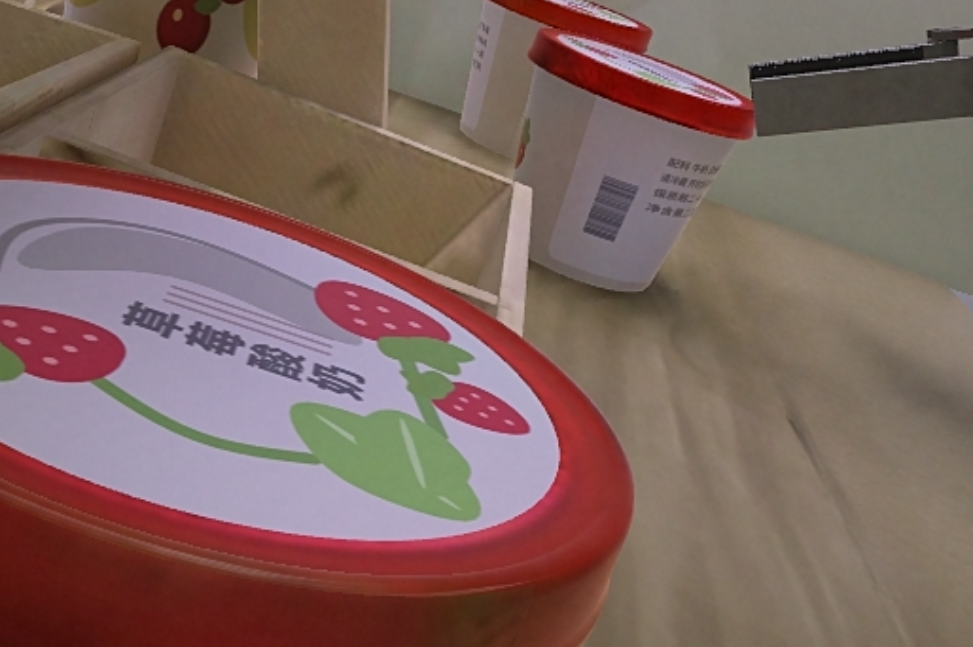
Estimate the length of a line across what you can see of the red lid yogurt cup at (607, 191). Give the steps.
Actual size ≈ 7.6 cm
Edge pixels: (517, 157), (686, 221)
Apparent size = √((686 − 517)² + (221 − 157)²) = 181 px
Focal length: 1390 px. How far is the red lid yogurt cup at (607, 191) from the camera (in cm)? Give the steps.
Distance = focal length × actual size ÷ apparent size = 1390 × 7.6 ÷ 181 = 58.4 cm
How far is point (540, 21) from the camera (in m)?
0.746
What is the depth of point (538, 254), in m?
0.587
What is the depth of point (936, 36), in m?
0.610
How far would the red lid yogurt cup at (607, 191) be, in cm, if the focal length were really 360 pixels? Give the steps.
Distance = focal length × actual size ÷ apparent size = 360 × 7.6 ÷ 181 = 15.1 cm
